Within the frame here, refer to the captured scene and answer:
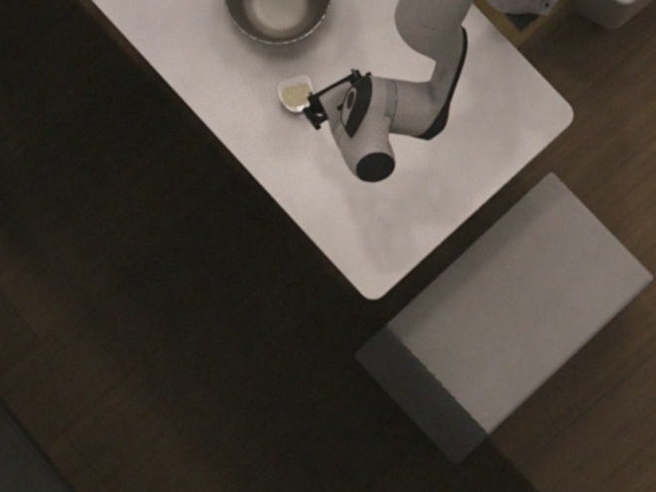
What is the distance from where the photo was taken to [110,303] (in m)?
3.94

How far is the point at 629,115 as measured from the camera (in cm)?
391.1

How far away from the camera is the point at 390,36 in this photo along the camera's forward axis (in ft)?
10.54

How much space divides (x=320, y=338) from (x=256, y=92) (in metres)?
0.89

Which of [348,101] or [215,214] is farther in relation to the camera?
[215,214]

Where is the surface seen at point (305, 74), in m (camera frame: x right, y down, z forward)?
(-0.045, -0.351, 3.214)

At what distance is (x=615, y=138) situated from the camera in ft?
12.82

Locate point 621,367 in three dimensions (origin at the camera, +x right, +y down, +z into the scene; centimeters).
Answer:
(71.8, 29.8, 385.5)

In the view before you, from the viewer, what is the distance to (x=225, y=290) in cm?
392.7

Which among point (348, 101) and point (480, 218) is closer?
point (348, 101)

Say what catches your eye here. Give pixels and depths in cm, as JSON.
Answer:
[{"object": "clear plastic container", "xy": [292, 82], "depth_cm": 316.1}]

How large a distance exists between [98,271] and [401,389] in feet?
3.06

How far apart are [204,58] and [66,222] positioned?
0.90 m

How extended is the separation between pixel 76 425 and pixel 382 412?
2.510 feet

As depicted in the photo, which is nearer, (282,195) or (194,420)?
(282,195)

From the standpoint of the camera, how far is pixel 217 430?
153.38 inches

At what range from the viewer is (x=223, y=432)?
12.778 ft

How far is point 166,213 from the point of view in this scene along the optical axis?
395.4cm
